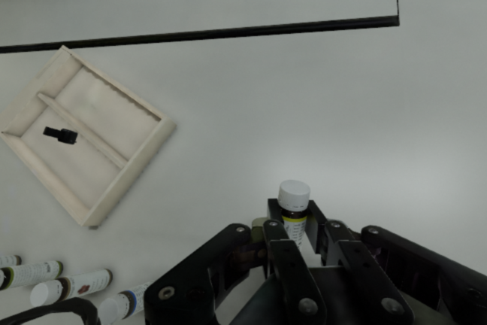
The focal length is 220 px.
1. How far in front of the tool tip does the white vial at (86, 284) sit along the gripper's axis, ignoring sideways offset?
A) 6.2 centimeters B) 4.0 centimeters
A
2. Lateral shift needed to align the end effector with the white vial at (86, 284)?
A) right: 21.6 centimeters B) left: 21.6 centimeters
B
3. What vertical offset, in the gripper frame, lies between the white vial at (86, 284) and the gripper's approach axis?
A) down: 11.7 centimeters B) up: 11.7 centimeters
A
4. Q: lateral offset of the beige tray at (112, 116) from the end effector's fingertips.
A) left: 25.6 centimeters B) right: 25.6 centimeters
A
5. how far forward must the claw go to be level with the beige tray at (112, 116)
A) 22.0 centimeters B) 11.5 centimeters
A
